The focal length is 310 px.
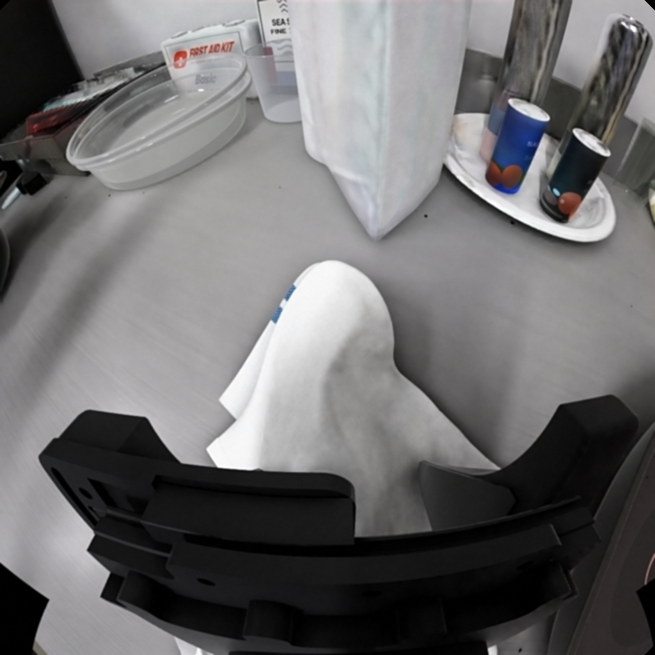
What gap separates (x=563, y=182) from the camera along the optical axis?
0.206m

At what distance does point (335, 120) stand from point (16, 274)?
43.7cm

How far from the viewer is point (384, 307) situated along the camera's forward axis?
0.556 feet

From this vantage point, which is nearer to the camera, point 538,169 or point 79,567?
point 79,567

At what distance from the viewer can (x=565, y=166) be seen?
19.6cm

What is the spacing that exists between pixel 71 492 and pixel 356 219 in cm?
25.2

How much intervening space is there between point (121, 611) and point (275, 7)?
2.074ft

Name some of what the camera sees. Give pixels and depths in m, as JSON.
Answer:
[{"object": "blue salt can", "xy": [520, 123], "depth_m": 0.189}, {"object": "clear plastic bowl", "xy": [189, 97], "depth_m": 0.366}, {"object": "dark pepper can", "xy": [581, 174], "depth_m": 0.186}, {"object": "steel grinder", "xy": [595, 108], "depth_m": 0.165}]

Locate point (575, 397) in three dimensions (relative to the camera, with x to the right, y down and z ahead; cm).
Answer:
(17.6, 5.0, 17.1)

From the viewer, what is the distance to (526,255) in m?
0.225

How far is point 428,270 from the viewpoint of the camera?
222 millimetres

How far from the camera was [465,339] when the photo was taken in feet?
0.645

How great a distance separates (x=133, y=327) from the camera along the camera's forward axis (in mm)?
218

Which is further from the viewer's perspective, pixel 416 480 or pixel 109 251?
pixel 109 251

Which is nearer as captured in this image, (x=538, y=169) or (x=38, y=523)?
(x=38, y=523)

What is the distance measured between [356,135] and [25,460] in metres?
0.378

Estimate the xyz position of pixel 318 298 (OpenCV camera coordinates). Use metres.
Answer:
(-0.005, -0.015, 0.164)

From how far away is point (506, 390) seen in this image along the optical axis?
0.179 m
